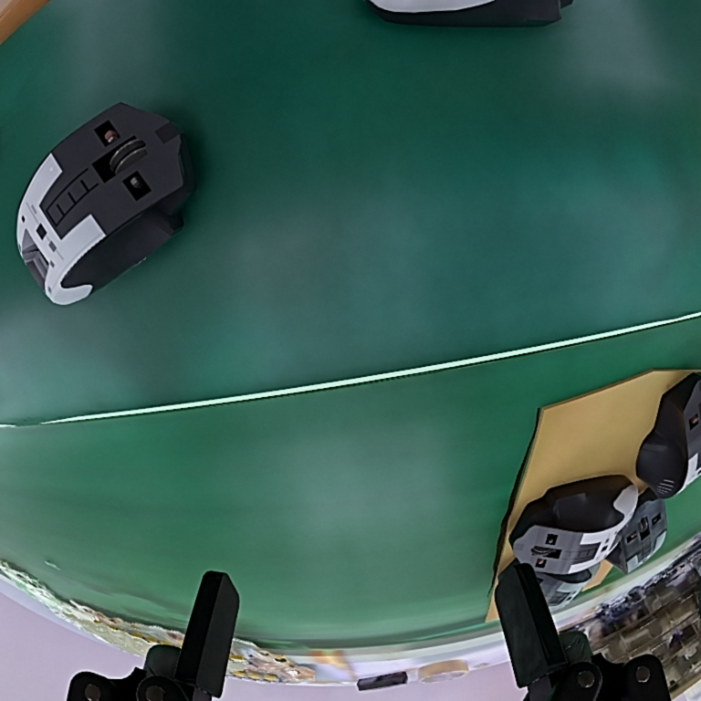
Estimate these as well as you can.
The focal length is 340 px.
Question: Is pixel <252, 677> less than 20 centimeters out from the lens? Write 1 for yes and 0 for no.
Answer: 0

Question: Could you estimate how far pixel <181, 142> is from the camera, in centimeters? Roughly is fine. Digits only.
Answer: 11

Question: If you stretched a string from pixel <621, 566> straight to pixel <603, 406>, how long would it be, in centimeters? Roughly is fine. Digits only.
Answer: 20

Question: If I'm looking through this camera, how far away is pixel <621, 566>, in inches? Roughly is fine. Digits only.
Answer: 8

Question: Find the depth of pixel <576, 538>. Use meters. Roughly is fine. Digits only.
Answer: 0.17

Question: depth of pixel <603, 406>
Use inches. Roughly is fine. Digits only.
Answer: 7

